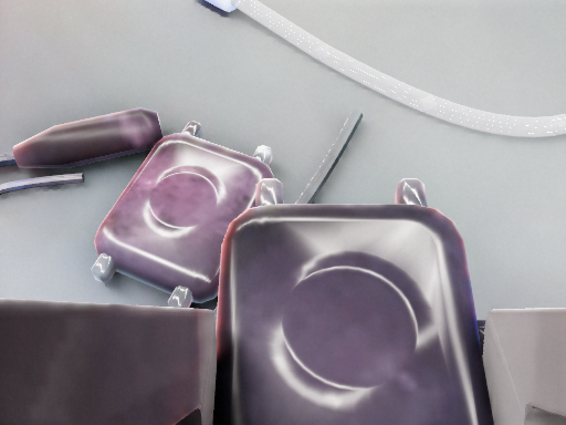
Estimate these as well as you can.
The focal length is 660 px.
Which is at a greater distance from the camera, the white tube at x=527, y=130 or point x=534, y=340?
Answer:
The white tube at x=527, y=130
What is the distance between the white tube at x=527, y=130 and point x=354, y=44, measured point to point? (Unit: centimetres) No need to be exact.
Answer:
6 centimetres
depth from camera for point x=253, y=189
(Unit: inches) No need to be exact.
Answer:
6 inches
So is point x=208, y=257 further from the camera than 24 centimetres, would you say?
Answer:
No
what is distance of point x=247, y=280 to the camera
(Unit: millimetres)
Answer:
87 millimetres
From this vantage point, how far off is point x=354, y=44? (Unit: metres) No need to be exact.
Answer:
0.20 metres
